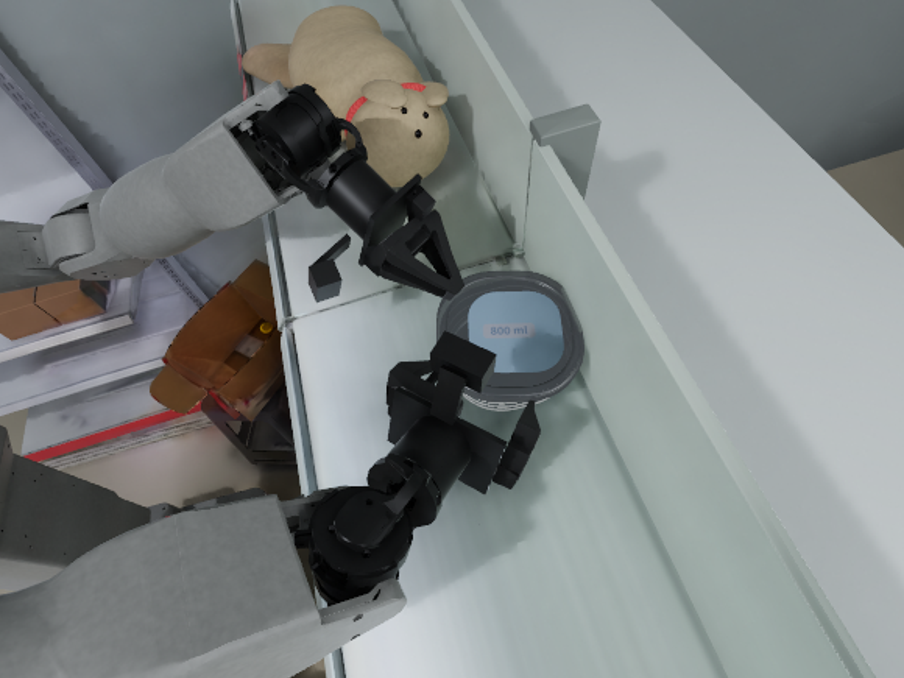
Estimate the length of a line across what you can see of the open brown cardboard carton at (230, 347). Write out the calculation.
True size: about 34.3 cm
Edges: (191, 316), (278, 386)
Apparent size = sqrt((278 - 191)^2 + (386 - 316)^2) = 112 px
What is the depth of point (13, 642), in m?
0.22
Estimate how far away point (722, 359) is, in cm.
48.2
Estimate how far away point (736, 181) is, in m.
0.58
